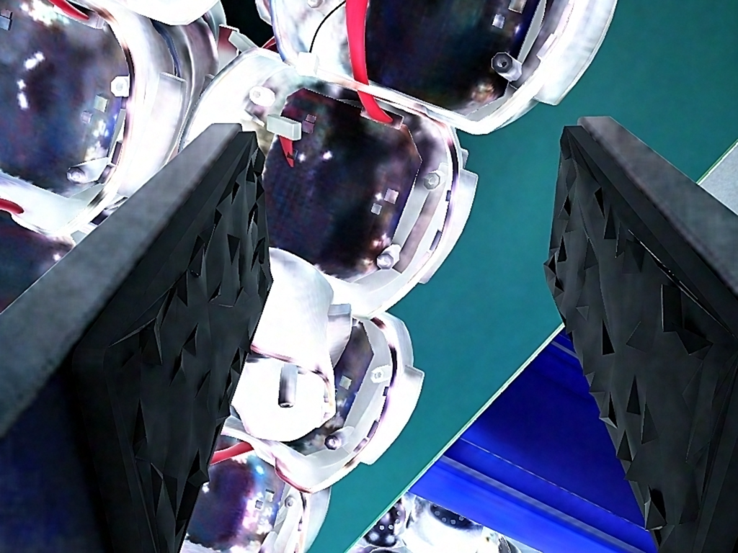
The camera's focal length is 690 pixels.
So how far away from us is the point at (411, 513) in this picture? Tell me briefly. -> I'd say 24.7 in.
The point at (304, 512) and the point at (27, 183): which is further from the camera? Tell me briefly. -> That would be the point at (304, 512).
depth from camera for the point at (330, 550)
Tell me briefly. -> 16.9 in, roughly.
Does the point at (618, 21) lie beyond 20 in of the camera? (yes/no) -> no
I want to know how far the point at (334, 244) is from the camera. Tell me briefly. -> Its depth is about 9.2 in.
